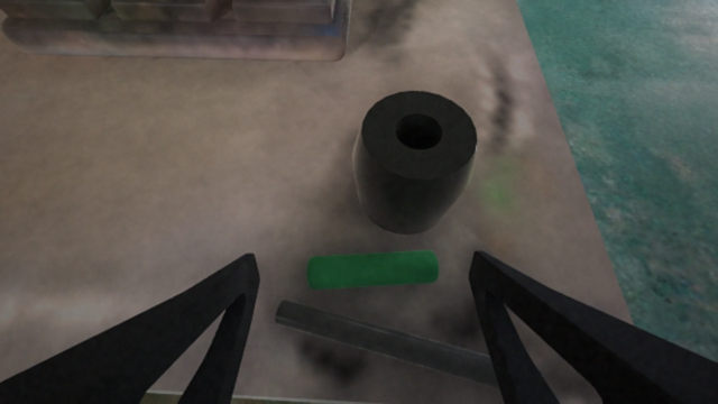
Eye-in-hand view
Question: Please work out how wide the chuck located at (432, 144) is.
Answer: roughly 4.7 centimeters

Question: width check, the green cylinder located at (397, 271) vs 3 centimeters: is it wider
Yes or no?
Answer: no

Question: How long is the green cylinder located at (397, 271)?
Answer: roughly 5.4 centimeters

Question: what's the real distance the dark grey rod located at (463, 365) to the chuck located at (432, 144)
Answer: roughly 8.6 centimeters

